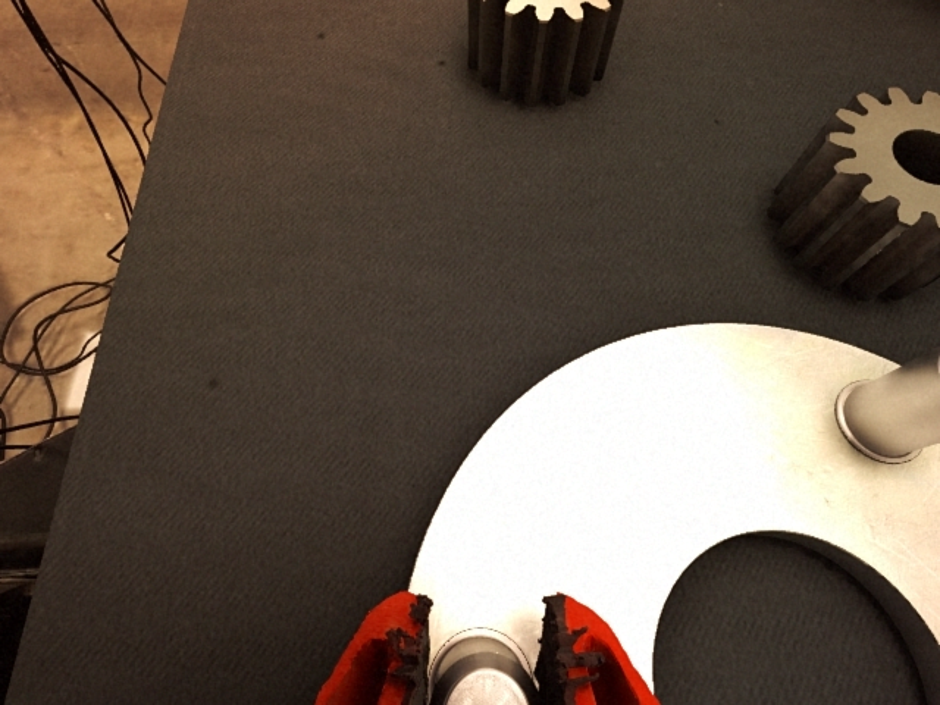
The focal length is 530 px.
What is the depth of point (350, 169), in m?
0.143
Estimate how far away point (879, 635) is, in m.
0.099
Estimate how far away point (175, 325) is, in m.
0.124
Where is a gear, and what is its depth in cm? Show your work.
Position in the image: (876, 178)
Opposite edges: (853, 98), (853, 292)
Size in the image = 292 - 98 = 194 px
Physical size ≈ 4.4 cm
Depth = focal length * physical size / size in the image = 530 * 4.4 / 194 = 12.0 cm
